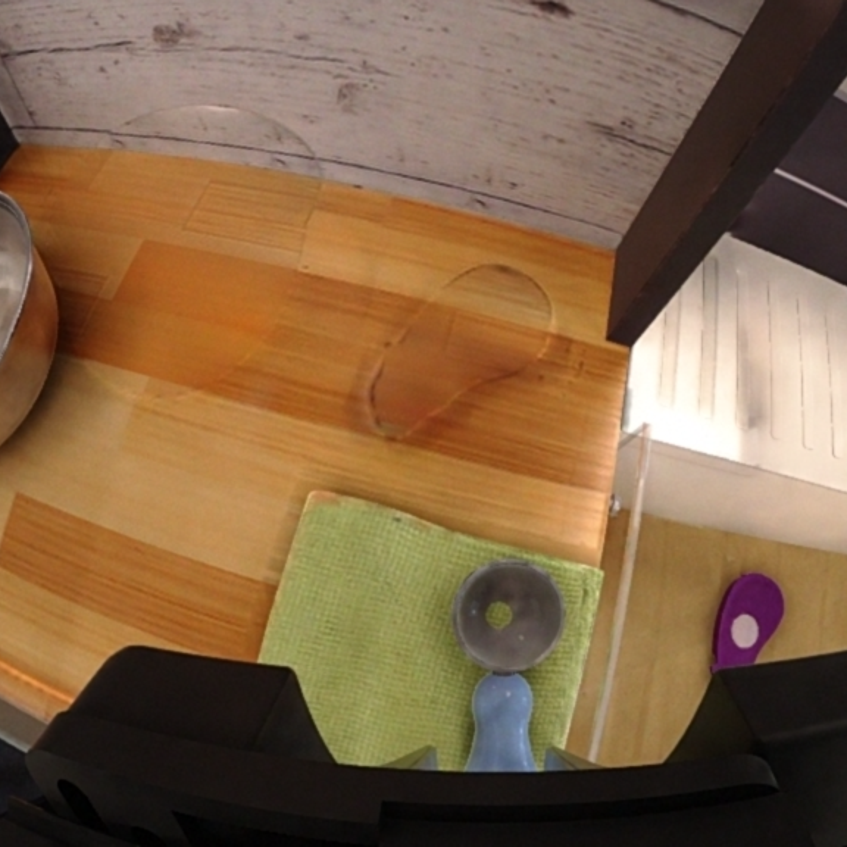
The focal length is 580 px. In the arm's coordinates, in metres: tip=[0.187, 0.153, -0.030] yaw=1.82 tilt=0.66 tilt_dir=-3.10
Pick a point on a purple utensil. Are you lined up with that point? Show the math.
Purple utensil: pixel (747, 605)
Where the gripper would land if lowered straight down: (483, 749)
Gap right in the image ≈ 0.169 m
Gap up in the image ≈ 0.041 m
Image right, in the arm's axes = (cos(yaw), sin(yaw)) = (cos(1.82), sin(1.82)) = (-0.247, 0.969)
Image up, in the arm's axes = (-sin(yaw), cos(yaw)) = (-0.969, -0.247)
Move = gap right × image right + gap up × image up = 0.169 × (-0.247, 0.969) + 0.041 × (-0.969, -0.247) = (-0.081, 0.154) m
Target = tip + move = (0.187, 0.153) + (-0.081, 0.154) = (0.106, 0.307) m
Length of the move = √((-0.081)² + 0.154²) = 0.174 m
Lined up (within 0.02 m)? 0.174 ≥ 0.02, so no
